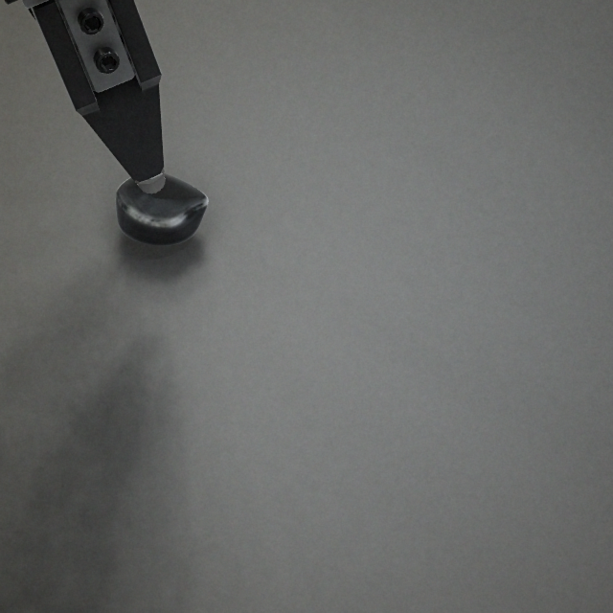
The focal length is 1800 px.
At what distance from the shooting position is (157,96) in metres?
0.40

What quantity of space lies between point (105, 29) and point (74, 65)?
1.0cm

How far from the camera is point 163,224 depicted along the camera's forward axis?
1.414 ft

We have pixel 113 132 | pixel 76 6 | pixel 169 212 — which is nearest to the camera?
pixel 76 6

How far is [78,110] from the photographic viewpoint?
1.270ft

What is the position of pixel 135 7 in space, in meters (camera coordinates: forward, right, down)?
(0.376, -0.036, -0.062)

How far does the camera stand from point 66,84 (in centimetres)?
38.1

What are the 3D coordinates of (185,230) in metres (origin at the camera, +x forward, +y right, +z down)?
(0.436, -0.029, -0.018)

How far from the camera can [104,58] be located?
38.0 centimetres

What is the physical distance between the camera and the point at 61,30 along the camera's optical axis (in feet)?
1.23

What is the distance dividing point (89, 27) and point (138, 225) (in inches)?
2.80

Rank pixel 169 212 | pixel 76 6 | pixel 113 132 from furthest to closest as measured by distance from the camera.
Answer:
pixel 169 212, pixel 113 132, pixel 76 6

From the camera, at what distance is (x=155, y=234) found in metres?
0.43

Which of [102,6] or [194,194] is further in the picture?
[194,194]

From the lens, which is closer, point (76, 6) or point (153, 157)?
point (76, 6)

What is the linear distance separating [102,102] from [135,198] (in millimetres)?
49

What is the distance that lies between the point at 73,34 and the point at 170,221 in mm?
69

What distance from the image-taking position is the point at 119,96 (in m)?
0.39

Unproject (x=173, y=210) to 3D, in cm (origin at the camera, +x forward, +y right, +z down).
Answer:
(43.5, -3.2, -2.3)

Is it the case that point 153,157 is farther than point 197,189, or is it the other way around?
point 197,189

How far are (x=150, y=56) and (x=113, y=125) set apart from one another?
22mm

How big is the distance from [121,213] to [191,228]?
17 millimetres

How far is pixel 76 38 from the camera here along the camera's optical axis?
14.80 inches
